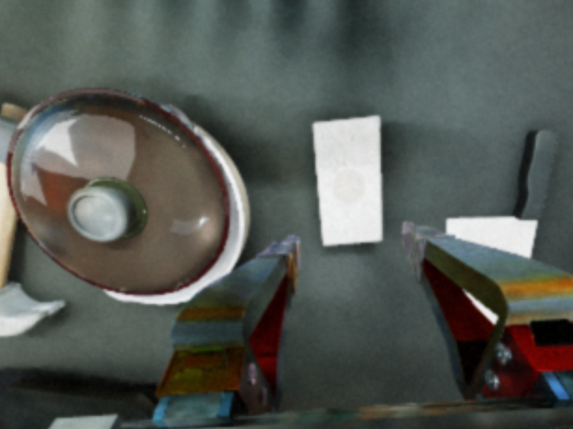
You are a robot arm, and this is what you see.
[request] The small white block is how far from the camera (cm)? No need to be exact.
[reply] That's 17 centimetres.
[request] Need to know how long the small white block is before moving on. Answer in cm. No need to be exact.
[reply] My estimate is 7 centimetres.
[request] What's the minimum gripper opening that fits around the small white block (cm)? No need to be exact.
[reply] I'd put it at 4 centimetres.
